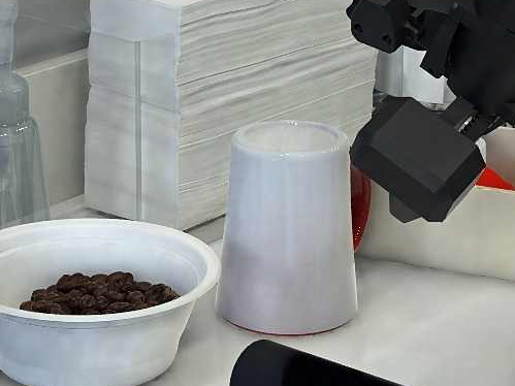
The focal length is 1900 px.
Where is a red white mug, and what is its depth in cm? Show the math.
Location: (298, 219)
Edges: (284, 336), (306, 120)
Span in the image = √((306 - 284)² + (336 - 120)²) = 217 px
Real span ≈ 13.5 cm
Depth = focal length · real span / span in the image = 1900 · 13.5 / 217 = 118.2 cm
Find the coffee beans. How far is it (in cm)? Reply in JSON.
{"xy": [138, 292], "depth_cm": 112.5}
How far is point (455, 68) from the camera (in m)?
1.011
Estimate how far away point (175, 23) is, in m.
1.253
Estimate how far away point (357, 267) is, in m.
1.255
